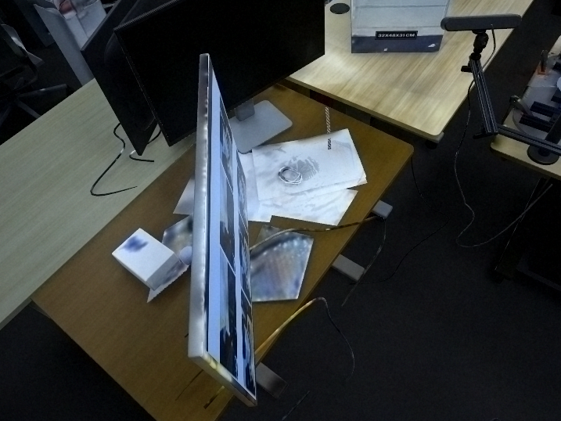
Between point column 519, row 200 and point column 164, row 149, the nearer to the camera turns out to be point column 164, row 149.
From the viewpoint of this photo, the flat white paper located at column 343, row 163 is 123 cm away.
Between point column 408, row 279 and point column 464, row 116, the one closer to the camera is point column 408, row 279.
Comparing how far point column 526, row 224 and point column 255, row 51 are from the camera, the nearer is point column 255, row 51.
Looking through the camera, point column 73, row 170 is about 131 cm away.
